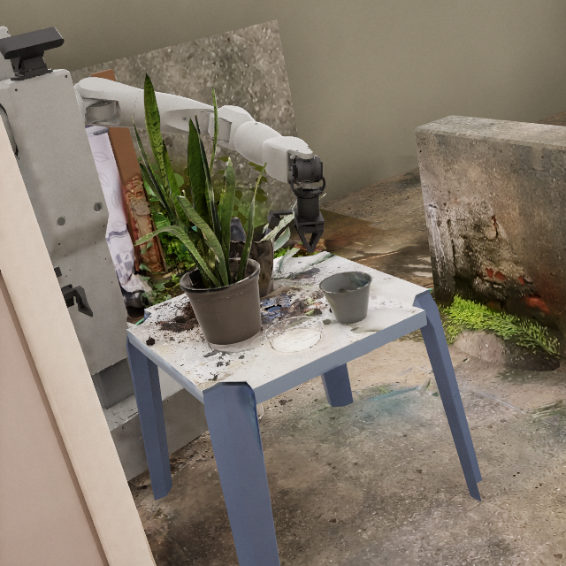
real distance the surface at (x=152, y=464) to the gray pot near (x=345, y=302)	87 centimetres
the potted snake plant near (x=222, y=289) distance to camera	196 centimetres
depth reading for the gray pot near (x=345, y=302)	198 centimetres
